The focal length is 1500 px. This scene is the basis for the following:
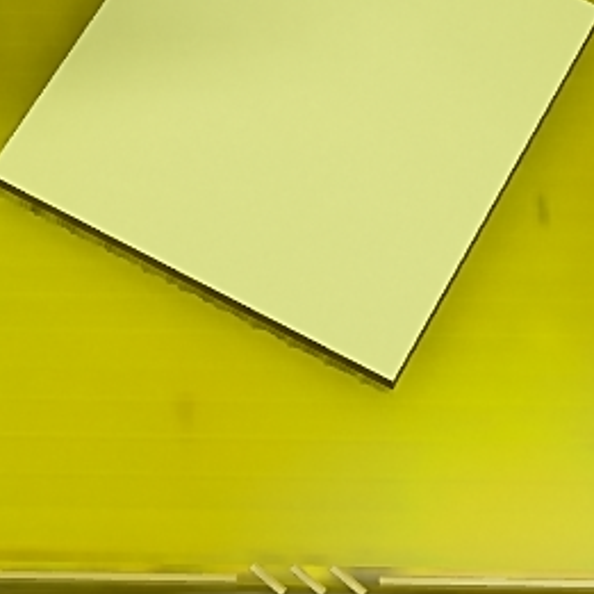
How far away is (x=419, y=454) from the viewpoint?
0.782ft

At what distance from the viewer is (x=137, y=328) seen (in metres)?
0.249

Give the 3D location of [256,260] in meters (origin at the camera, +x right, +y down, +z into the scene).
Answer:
(-0.007, -0.006, 0.246)

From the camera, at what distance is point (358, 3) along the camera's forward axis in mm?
261

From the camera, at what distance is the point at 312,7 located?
0.262 m

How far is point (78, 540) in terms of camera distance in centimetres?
23.7

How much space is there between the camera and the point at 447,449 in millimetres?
238

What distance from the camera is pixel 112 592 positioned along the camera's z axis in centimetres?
17.2

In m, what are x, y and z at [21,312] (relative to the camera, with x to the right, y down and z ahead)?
(-0.045, 0.003, 0.251)

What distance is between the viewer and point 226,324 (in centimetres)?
24.8

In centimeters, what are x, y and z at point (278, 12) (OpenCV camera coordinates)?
(-0.3, -4.9, 26.2)

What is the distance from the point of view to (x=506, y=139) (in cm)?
25.1
